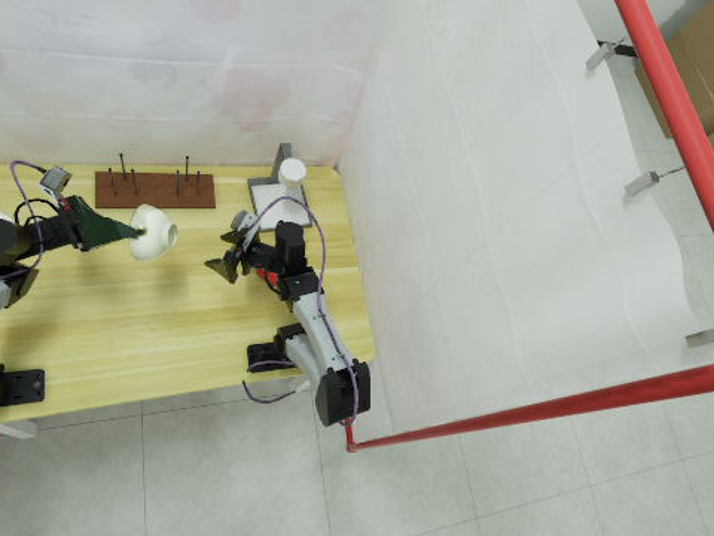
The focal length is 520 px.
Work out how far the white bowl located at 158,231 is from the rack located at 142,185. -> The rack located at 142,185 lies at a distance from the white bowl located at 158,231 of about 0.39 meters.
Depth estimate for the rack located at 142,185, please. -> The depth at the rack located at 142,185 is 1.37 meters.
What's the difference between how far the spot at pixel 405,524 is and how far the spot at pixel 87,311 is from the camera? -> The spot at pixel 405,524 is more remote from the camera than the spot at pixel 87,311 by 0.75 meters.
